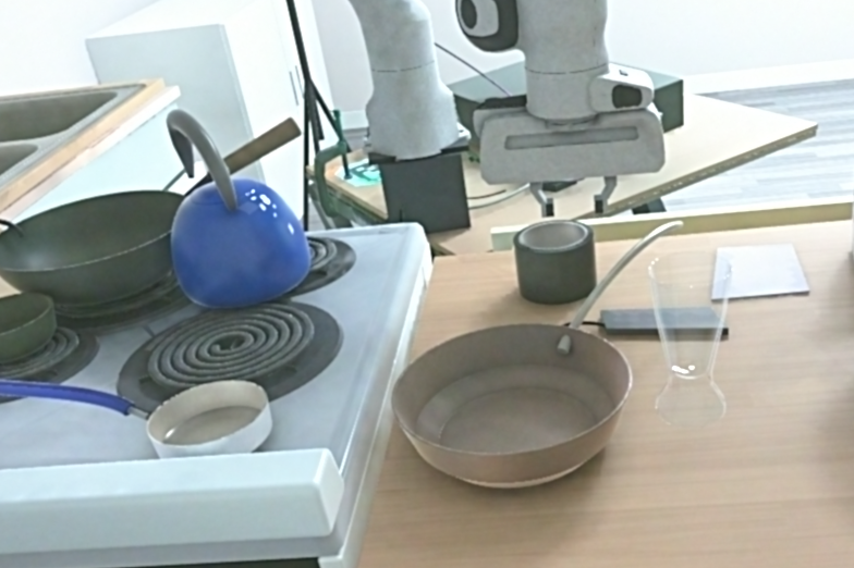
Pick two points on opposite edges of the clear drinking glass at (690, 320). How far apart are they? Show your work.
Physical span ≈ 15.4 cm
Edges: (690, 251), (690, 427)
Span in the image = 427 - 251 = 176 px
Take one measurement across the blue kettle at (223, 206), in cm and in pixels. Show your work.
Physical span ≈ 11.9 cm
Edges: (178, 209), (289, 204)
Span in the image = sqrt((289 - 178)^2 + (209 - 204)^2) = 111 px
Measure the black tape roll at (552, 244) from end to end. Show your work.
Physical span ≈ 9.1 cm
Edges: (515, 265), (595, 259)
Span in the image = sqrt((595 - 515)^2 + (265 - 259)^2) = 80 px
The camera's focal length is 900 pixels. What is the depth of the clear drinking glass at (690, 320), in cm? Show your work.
Depth = focal length * physical span / span in the image = 900 * 15.4 / 176 = 78.8 cm
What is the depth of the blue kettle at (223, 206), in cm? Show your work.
Depth = focal length * physical span / span in the image = 900 * 11.9 / 111 = 96.5 cm
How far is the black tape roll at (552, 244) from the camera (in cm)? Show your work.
Depth = focal length * physical span / span in the image = 900 * 9.1 / 80 = 102.4 cm
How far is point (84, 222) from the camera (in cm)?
118.2
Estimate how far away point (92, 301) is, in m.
1.039
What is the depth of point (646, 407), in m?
0.835
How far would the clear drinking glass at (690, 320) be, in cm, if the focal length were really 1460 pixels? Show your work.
Depth = focal length * physical span / span in the image = 1460 * 15.4 / 176 = 127.8 cm
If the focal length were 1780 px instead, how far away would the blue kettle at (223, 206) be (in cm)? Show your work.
Depth = focal length * physical span / span in the image = 1780 * 11.9 / 111 = 190.8 cm
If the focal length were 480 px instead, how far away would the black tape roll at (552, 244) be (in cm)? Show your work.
Depth = focal length * physical span / span in the image = 480 * 9.1 / 80 = 54.6 cm
